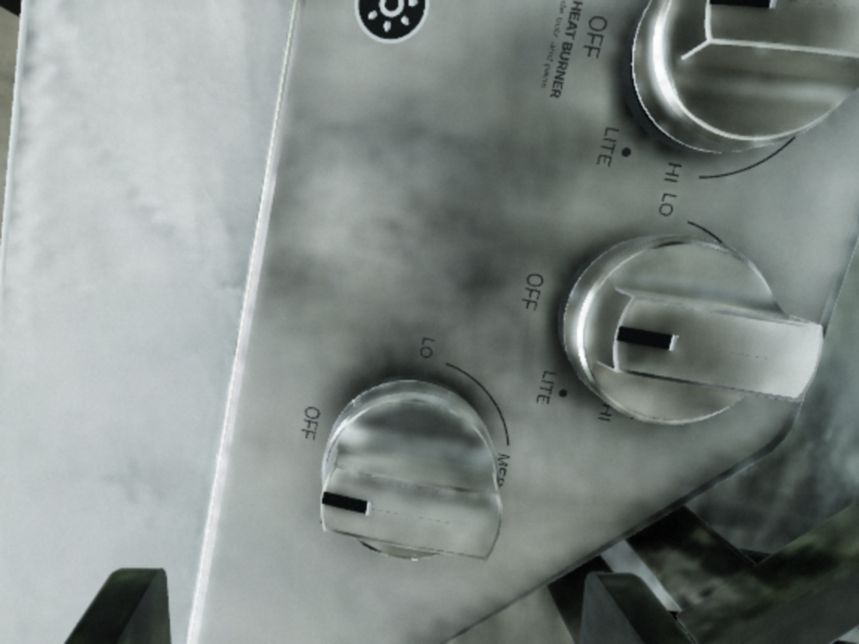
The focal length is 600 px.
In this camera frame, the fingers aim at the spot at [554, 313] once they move up.
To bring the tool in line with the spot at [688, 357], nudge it right.
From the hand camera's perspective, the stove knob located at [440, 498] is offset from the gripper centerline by 0.1cm up.
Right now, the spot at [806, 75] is 12.6cm from the gripper tips.
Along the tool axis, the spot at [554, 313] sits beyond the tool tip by 6.8cm.
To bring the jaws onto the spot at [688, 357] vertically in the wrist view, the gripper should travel 3.2cm up.
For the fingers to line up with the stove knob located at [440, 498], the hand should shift 1.5cm right.
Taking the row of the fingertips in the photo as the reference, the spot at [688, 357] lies above it.
